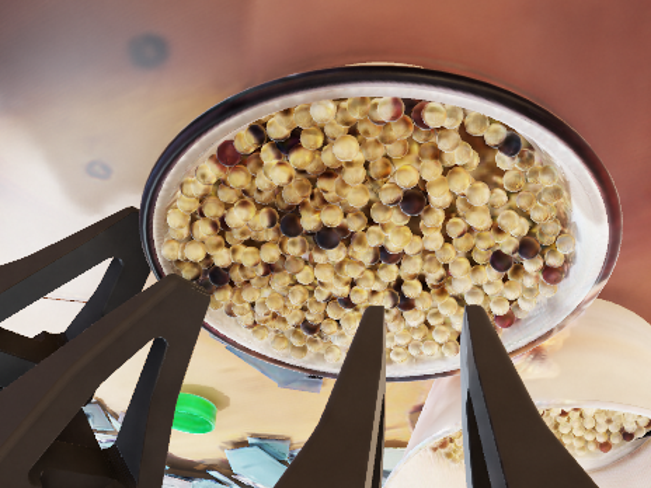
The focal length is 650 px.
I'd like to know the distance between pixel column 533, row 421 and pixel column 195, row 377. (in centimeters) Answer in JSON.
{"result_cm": 24.2}
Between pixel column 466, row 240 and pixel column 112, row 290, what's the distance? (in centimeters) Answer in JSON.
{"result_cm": 9.8}
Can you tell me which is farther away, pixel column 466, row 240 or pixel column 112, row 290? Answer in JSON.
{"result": "pixel column 112, row 290"}
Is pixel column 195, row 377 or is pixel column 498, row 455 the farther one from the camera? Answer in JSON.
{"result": "pixel column 195, row 377"}
